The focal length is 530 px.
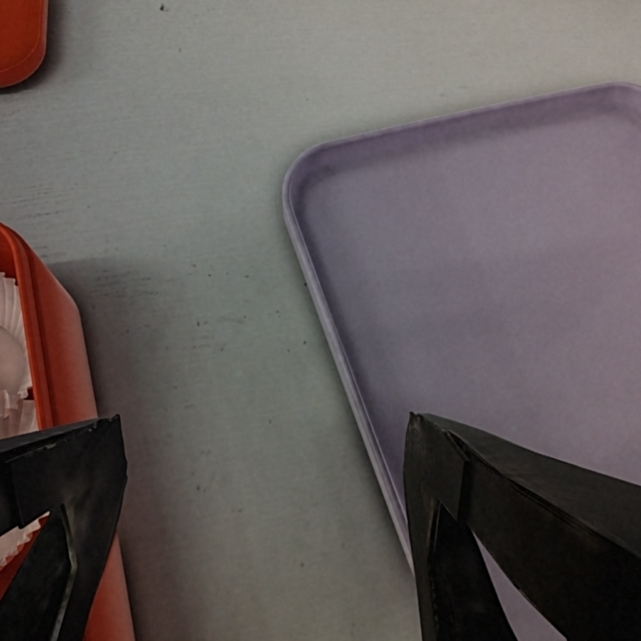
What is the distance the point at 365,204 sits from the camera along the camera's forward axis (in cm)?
25.5

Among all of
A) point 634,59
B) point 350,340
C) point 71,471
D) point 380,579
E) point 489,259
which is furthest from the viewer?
point 634,59

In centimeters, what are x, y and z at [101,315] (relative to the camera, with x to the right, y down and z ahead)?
(-9.2, -0.2, 22.3)

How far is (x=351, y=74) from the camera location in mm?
283

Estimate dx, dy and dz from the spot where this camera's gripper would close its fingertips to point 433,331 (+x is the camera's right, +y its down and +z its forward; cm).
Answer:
(6.1, -1.9, 13.9)

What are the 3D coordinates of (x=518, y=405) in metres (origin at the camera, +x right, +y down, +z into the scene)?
(0.086, 0.037, 0.231)

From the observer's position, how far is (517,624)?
0.202 m

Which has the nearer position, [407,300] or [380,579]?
[380,579]

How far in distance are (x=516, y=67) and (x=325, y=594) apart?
0.287m

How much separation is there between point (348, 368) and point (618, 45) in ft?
0.882

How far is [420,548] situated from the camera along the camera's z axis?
8.5 cm

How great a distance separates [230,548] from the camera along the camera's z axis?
0.200 metres

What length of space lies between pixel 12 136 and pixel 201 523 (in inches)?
7.62

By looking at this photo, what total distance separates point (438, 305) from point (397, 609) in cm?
12.5

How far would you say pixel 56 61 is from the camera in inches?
10.28

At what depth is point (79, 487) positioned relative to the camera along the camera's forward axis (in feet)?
0.266

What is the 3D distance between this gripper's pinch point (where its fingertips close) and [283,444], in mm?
119

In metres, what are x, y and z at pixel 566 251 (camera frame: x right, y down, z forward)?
(0.121, -0.034, 0.261)

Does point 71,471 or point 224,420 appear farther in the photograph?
point 224,420

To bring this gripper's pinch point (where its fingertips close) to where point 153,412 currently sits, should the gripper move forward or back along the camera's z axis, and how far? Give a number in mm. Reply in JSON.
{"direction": "forward", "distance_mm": 114}

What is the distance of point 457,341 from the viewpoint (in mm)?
237

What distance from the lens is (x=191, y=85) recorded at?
267mm

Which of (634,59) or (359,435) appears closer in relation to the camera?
(359,435)

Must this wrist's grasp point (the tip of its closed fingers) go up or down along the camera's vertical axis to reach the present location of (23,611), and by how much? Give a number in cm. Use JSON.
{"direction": "down", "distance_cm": 1.7}

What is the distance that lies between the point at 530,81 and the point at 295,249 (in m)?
0.175

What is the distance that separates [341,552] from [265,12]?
273 mm

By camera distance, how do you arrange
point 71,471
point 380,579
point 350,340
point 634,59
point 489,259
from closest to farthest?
point 71,471
point 380,579
point 350,340
point 489,259
point 634,59
